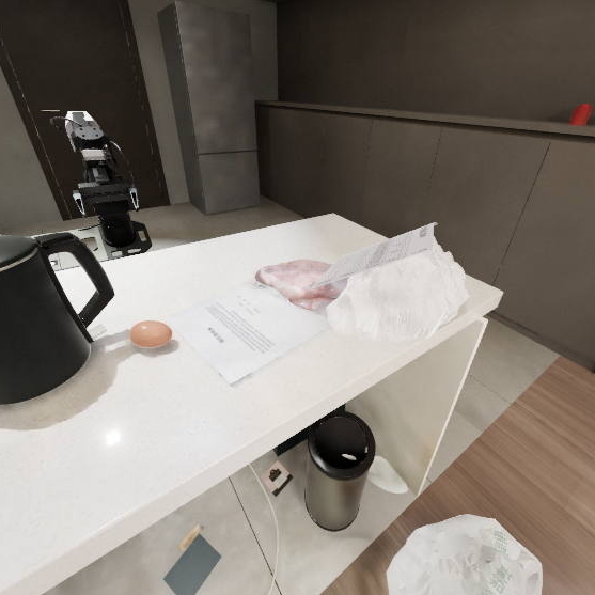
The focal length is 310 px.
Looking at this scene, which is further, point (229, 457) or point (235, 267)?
point (235, 267)

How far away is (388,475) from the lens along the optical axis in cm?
113.6

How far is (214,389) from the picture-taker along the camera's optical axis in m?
0.438

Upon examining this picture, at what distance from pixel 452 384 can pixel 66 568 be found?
748 mm

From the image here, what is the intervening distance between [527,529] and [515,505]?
67mm

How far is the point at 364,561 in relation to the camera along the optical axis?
3.148 ft

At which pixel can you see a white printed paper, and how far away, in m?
[270,322], 0.553 m

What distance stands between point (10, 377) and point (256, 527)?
929 mm

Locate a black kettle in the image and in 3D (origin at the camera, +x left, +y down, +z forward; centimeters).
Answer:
(26, 306), at (32.0, 0.8, 38.1)

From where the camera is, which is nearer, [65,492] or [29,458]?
[65,492]

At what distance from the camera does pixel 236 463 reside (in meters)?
0.379

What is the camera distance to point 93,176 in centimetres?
76.8

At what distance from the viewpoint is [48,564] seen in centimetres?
29.1

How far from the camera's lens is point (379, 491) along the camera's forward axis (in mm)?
1113

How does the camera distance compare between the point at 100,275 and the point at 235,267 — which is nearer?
the point at 100,275

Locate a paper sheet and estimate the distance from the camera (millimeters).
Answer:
[345, 264], 594 millimeters

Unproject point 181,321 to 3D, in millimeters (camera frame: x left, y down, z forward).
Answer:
(204, 39, 556)

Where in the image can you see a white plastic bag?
(425,296)

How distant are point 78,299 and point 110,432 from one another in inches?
13.33

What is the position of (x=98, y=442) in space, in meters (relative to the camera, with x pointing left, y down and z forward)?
(0.229, 0.167, 0.377)

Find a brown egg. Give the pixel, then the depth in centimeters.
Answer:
(141, 335), 47.5 centimeters

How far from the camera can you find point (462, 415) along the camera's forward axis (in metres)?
1.359
